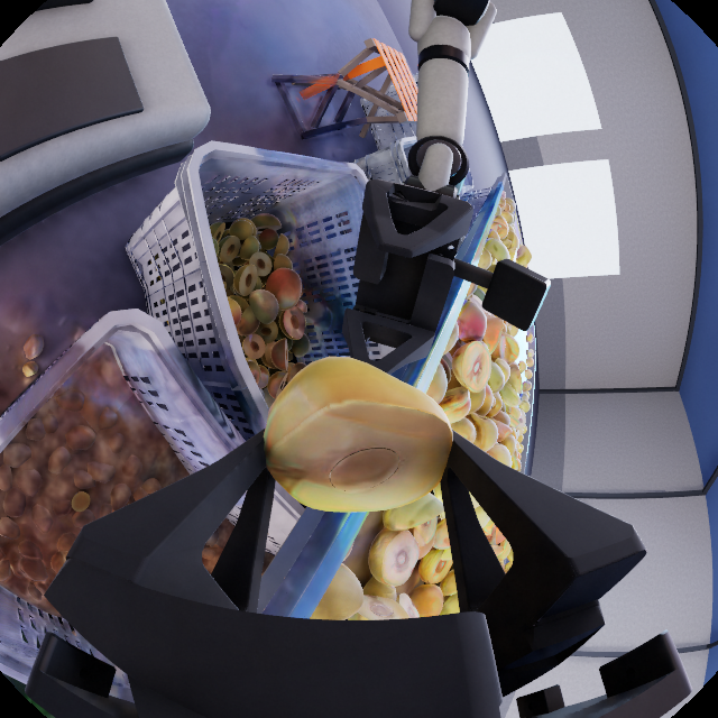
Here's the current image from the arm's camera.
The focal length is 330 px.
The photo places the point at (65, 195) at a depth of 26.9 centimetres.
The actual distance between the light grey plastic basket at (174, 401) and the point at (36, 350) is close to 28.3 centimetres.
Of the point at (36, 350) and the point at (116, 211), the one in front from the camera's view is the point at (36, 350).
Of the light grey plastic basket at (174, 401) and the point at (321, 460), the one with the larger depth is the light grey plastic basket at (174, 401).
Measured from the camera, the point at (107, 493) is 28.3 centimetres away.
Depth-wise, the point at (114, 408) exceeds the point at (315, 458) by 20.8 centimetres.
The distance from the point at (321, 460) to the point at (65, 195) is 48.1 centimetres.
